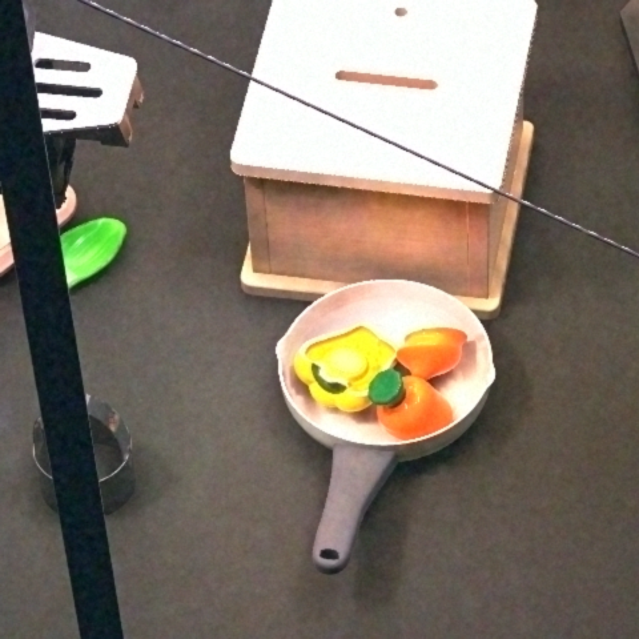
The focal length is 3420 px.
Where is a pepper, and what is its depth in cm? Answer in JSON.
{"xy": [356, 349], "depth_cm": 189.0}
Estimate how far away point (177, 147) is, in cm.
202.1
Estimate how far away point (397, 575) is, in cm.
182.1
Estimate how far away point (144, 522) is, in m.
1.847
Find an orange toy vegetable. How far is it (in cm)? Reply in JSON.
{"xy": [422, 412], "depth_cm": 185.7}
